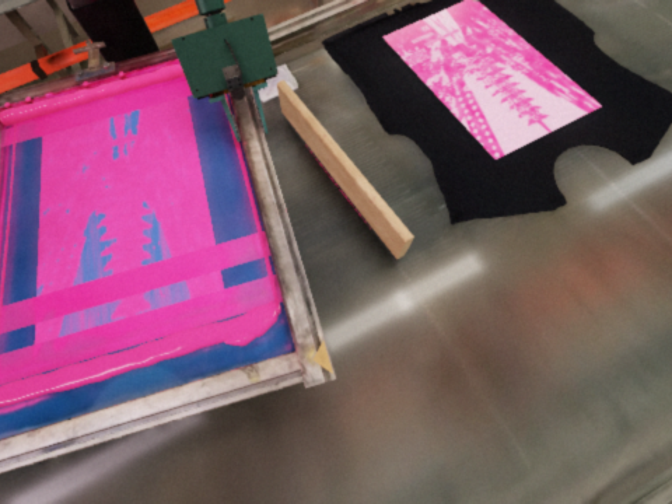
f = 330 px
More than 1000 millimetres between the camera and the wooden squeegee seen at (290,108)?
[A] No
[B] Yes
A

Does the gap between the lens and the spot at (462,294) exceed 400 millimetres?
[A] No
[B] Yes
B

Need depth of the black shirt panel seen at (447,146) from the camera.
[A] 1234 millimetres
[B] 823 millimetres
B

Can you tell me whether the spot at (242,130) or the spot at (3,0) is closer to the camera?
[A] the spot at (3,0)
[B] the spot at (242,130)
B

